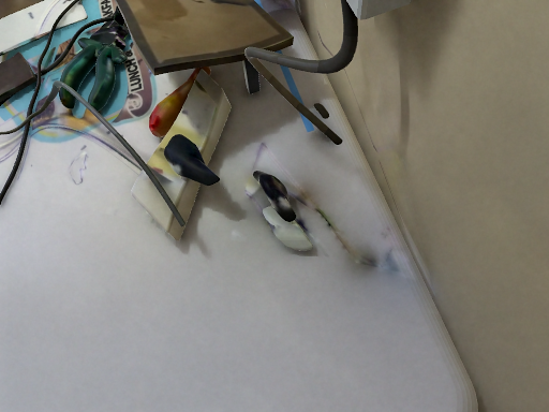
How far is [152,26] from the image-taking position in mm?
407

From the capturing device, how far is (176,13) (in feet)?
1.40

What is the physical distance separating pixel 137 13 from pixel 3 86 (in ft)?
0.71

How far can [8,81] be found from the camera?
49.7 centimetres

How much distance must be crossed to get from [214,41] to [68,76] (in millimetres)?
212

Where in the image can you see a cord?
[168, 202]

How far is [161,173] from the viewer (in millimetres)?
395

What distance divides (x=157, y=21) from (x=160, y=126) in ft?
0.36

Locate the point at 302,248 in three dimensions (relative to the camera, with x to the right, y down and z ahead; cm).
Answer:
(2.8, 4.1, 37.1)

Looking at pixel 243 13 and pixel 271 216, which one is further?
pixel 243 13

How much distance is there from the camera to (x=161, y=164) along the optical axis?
15.74 inches

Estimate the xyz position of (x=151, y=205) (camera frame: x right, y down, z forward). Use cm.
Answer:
(-12.3, -0.1, 38.3)

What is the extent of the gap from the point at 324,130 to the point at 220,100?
12.1 centimetres

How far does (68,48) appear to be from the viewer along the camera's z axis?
507 millimetres

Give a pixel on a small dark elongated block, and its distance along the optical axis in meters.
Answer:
[281,201], 0.371 meters

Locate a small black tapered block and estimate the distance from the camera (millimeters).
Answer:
(180,158), 383 millimeters

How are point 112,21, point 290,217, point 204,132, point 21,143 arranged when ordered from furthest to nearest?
point 112,21 > point 21,143 > point 204,132 > point 290,217

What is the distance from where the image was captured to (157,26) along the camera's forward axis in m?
0.41

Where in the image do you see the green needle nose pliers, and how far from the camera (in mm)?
(107, 46), 495 mm

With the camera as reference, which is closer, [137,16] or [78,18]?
[137,16]

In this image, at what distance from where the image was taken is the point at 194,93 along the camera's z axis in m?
0.43
